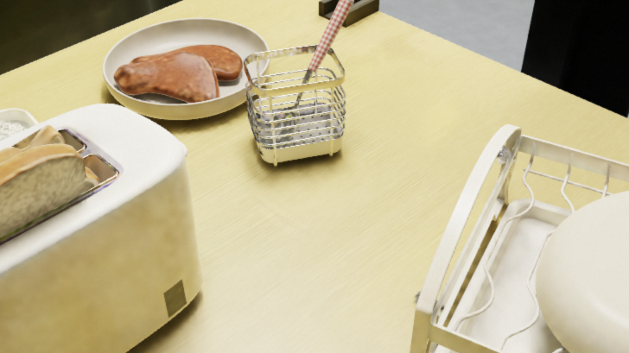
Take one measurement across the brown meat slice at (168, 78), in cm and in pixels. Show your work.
Actual size ≈ 12.3 cm
Opposite edges: (118, 85), (215, 73)
Size in the image = sqrt((215 - 118)^2 + (85 - 73)^2) = 98 px
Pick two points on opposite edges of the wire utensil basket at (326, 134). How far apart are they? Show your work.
Actual size ≈ 10.8 cm
Opposite edges: (247, 111), (345, 98)
Size in the image = sqrt((345 - 247)^2 + (111 - 98)^2) = 99 px
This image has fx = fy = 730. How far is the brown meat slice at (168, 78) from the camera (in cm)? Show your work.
Depth = focal length * actual size / size in the image = 730 * 12.3 / 98 = 91.6 cm
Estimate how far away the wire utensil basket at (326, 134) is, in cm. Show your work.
Depth = focal length * actual size / size in the image = 730 * 10.8 / 99 = 79.6 cm
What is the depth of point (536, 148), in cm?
70.0
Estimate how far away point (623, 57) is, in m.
1.140
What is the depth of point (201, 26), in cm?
101.8
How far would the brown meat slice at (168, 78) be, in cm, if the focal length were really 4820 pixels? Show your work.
Depth = focal length * actual size / size in the image = 4820 * 12.3 / 98 = 605.0 cm
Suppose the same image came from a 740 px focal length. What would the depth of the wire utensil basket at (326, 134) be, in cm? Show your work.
Depth = focal length * actual size / size in the image = 740 * 10.8 / 99 = 80.7 cm
